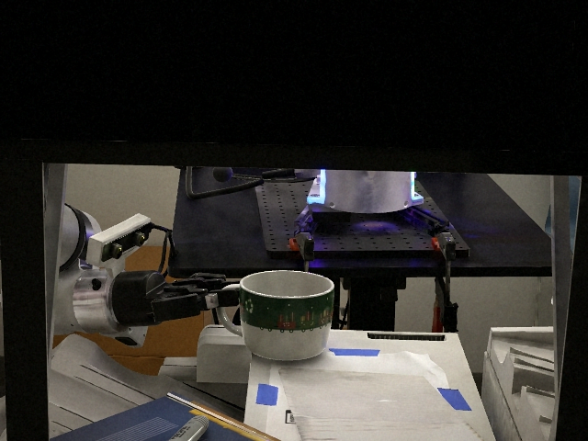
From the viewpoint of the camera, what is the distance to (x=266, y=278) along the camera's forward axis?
5.061ft

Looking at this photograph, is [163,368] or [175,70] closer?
[175,70]

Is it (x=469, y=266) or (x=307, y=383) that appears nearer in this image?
(x=307, y=383)

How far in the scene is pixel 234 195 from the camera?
2117 mm

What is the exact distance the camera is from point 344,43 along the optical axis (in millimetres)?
764

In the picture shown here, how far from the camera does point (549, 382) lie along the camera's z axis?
1297mm

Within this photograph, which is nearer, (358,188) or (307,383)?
(307,383)

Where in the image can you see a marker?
(189, 434)

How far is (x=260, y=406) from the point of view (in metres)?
1.342

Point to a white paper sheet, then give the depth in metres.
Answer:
(277, 428), 1.285 metres

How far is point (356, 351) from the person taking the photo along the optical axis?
4.981ft

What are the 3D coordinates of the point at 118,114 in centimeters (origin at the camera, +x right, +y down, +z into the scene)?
(-11.5, -7.0, 77.8)

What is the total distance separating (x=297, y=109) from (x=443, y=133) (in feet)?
0.321

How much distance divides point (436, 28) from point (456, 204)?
1.333m

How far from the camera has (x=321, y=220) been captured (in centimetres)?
182.4

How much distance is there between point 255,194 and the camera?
6.882ft

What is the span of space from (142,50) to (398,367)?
79.6 cm

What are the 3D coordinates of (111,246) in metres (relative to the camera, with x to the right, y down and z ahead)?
(-0.237, 0.034, 1.531)

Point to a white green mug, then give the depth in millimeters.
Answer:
[286,303], 1436 millimeters

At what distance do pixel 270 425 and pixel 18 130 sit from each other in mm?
604
